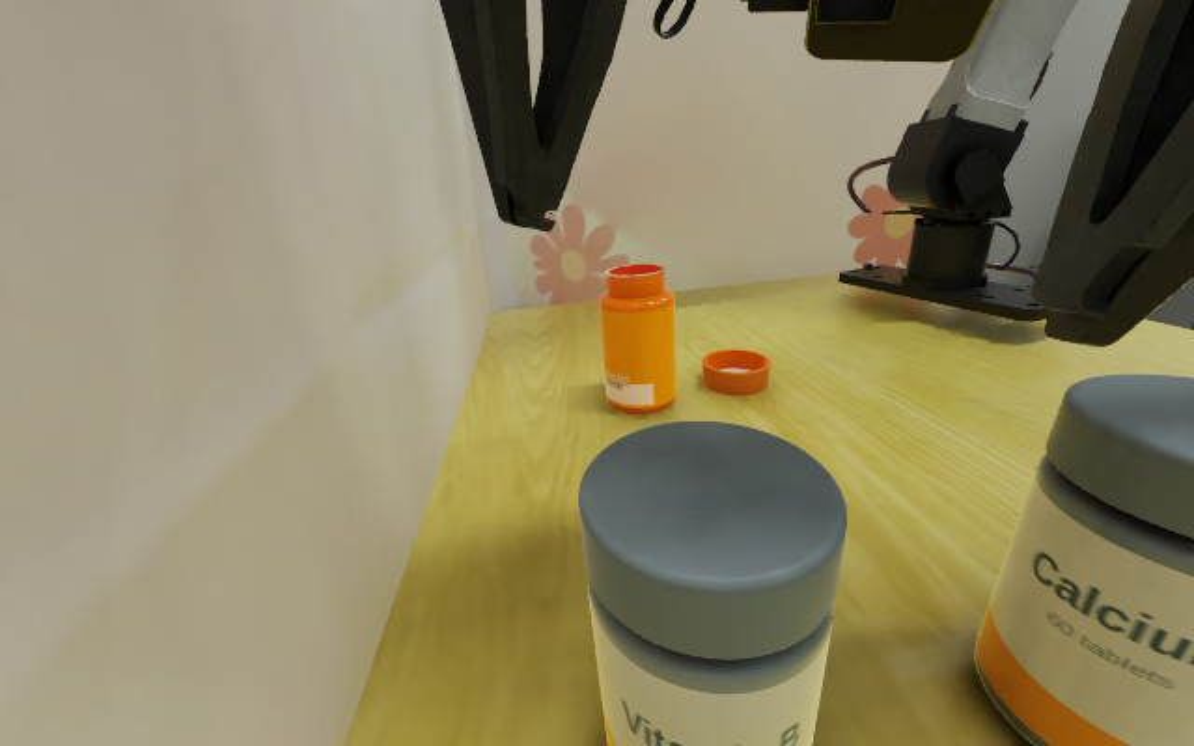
Input: In the real world, how wide is the orange vitamin bottle at x=633, y=331?
Output: Best guess: 2.0in.
Input: In the real world, how wide is the vitamin jar lid at x=765, y=510?
Output: Best guess: 1.7in.
Input: Which of the two, the vitamin jar lid at x=765, y=510 or the orange bottle lid at x=726, y=375, is further from the camera?
Output: Looks like the orange bottle lid.
Input: What's the real length of the orange vitamin bottle at x=633, y=331, longest dimension?
Output: Roughly 4.1in at its longest.
Input: What's the camera's distance to the orange vitamin bottle at x=633, y=331?
Output: 11.4in, roughly.
